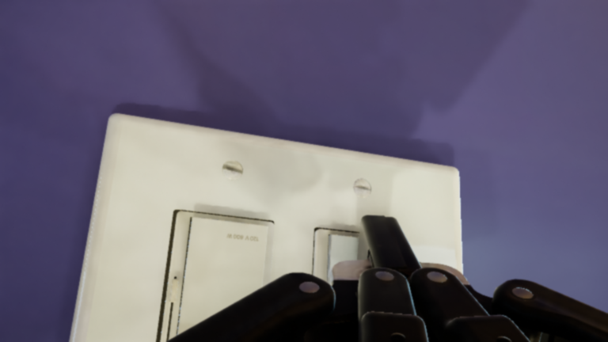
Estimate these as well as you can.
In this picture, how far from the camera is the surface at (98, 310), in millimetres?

Estimated at 149 mm.

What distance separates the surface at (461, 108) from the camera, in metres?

The surface at (461, 108) sits about 0.219 m away.

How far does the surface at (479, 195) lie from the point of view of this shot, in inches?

Depth: 8.3 in.

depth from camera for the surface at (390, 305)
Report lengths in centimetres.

About 11.1 cm from the camera.

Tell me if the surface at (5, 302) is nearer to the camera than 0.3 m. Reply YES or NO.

YES

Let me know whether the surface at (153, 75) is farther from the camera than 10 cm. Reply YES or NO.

YES

